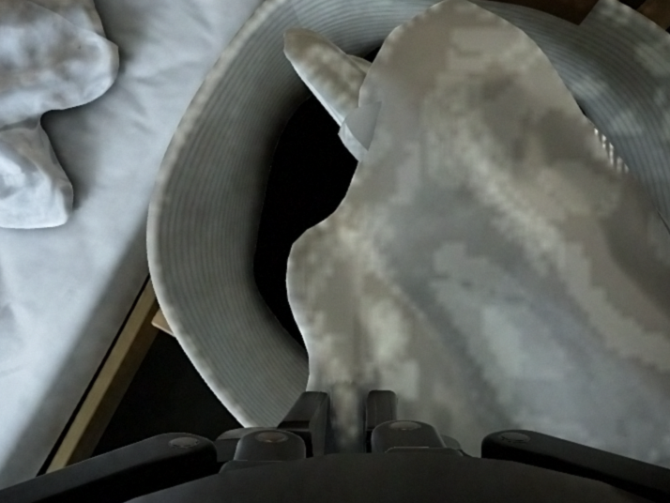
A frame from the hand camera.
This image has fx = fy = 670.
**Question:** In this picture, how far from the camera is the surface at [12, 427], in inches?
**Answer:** 31.3 inches

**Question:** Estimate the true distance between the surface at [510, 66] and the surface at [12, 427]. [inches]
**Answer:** 31.5 inches

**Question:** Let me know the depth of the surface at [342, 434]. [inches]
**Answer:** 5.9 inches

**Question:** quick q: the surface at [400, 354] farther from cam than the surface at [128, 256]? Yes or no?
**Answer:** no

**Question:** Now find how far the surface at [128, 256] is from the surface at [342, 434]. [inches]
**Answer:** 28.8 inches

